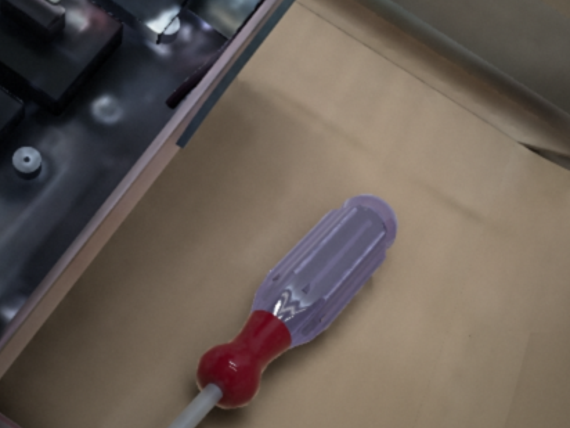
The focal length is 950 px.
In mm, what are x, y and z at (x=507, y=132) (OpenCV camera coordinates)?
(94, -34, 399)

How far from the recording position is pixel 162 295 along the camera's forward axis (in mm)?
297

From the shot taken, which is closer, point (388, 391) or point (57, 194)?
point (57, 194)

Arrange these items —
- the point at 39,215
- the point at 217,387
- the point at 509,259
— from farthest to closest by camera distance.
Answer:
the point at 509,259
the point at 217,387
the point at 39,215

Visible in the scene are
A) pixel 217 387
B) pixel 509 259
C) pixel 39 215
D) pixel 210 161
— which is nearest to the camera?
pixel 39 215

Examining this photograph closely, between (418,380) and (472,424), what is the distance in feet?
0.074

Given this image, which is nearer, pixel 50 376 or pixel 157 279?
pixel 50 376

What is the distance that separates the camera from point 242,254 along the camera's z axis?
1.038 feet

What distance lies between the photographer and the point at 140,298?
0.293m

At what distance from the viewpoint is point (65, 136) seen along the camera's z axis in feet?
0.716

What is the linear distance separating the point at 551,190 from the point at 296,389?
6.00 inches

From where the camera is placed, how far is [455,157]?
1.244ft

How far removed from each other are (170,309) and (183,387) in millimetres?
25

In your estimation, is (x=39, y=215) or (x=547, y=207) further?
(x=547, y=207)

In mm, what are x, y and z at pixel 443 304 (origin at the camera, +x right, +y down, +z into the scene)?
(56, 32, 337)

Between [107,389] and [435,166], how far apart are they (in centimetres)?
16.2

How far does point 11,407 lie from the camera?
0.261 metres

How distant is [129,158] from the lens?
0.220m

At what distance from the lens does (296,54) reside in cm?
37.7

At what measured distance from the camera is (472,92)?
40.1 cm

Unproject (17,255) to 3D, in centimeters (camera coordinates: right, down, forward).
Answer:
(-5.8, 0.9, 20.8)

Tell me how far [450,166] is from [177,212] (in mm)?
118

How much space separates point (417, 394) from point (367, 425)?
2.3 centimetres
